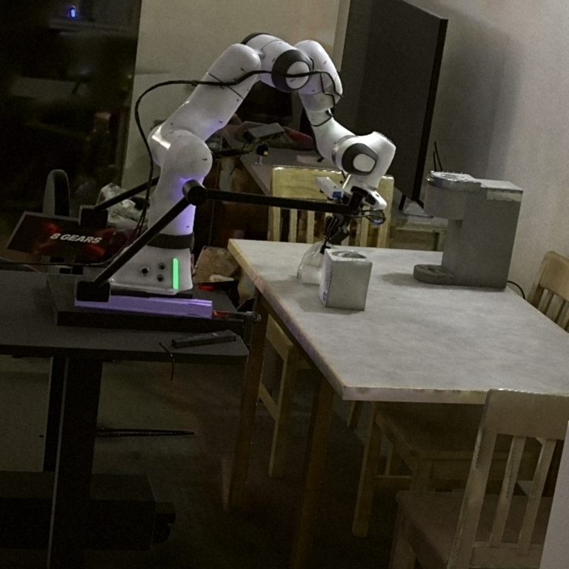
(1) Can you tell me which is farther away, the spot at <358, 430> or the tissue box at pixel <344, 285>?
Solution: The spot at <358, 430>
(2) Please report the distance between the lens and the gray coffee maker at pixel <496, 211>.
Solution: 4.03 meters
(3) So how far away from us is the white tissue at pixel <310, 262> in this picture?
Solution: 3.91 meters
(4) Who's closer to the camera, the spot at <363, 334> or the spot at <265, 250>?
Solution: The spot at <363, 334>
